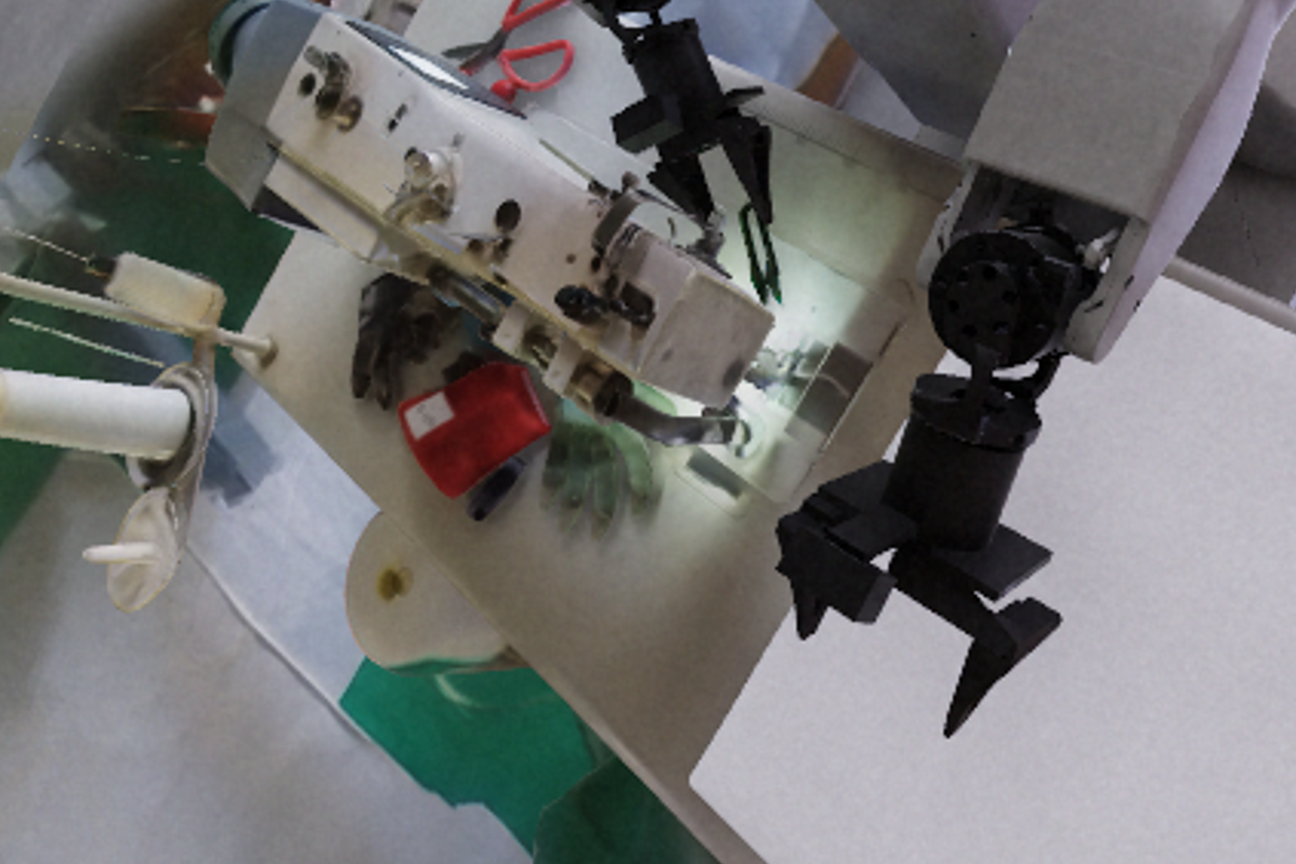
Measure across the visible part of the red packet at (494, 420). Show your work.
Real span ≈ 12.9 cm
Edge pixels: (413, 457), (539, 401)
Span in pixels = sqrt((539 - 413)^2 + (457 - 401)^2) = 138 px
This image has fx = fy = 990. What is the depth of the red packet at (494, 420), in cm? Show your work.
Depth = focal length * real span / span in pixels = 990 * 12.9 / 138 = 92.5 cm
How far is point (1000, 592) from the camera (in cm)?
44.4
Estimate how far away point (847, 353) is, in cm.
74.9
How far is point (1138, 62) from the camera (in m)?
0.417
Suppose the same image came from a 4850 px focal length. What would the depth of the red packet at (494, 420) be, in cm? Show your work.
Depth = focal length * real span / span in pixels = 4850 * 12.9 / 138 = 453.4 cm
